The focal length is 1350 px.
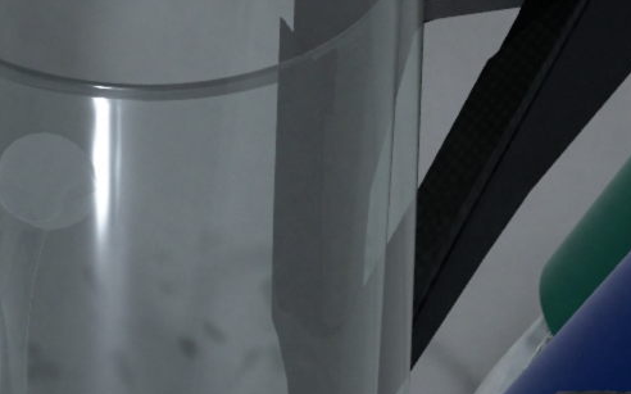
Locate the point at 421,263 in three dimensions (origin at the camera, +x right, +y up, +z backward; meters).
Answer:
(0.013, -0.008, -0.165)

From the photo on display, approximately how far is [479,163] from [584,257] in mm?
218

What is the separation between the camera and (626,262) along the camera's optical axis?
0.27m

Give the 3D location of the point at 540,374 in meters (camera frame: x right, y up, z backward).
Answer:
(0.047, -0.037, -0.283)

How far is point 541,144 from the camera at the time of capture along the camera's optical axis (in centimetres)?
16.6

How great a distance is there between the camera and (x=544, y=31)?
16.3cm

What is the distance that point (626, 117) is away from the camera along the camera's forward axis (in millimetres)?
523

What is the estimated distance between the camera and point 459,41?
50.0cm

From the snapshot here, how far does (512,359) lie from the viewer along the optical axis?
1.222ft

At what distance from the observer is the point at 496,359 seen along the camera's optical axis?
0.41 m

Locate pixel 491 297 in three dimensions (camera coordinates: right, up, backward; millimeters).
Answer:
(55, -31, -424)

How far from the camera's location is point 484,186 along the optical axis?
0.16 m

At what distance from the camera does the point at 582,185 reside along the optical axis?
48.3cm
